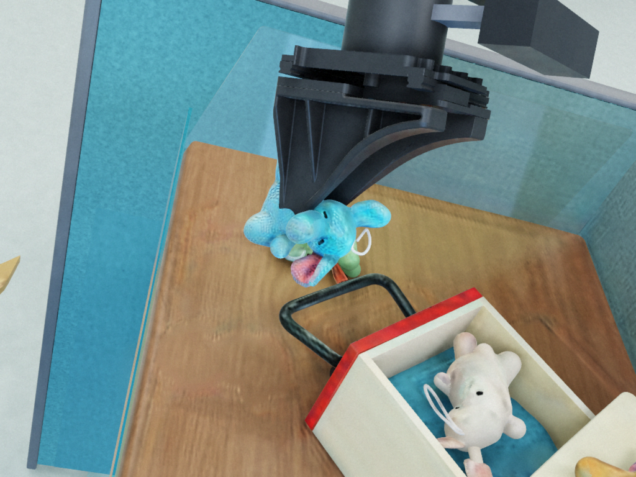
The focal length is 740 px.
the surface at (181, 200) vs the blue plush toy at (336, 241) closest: blue plush toy at (336, 241)
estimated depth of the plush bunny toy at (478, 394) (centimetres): 43.1
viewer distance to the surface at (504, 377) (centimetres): 45.2
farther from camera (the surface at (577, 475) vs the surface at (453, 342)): surface at (453, 342)
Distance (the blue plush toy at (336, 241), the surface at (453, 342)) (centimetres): 12.8
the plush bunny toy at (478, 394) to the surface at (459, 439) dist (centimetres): 2.8
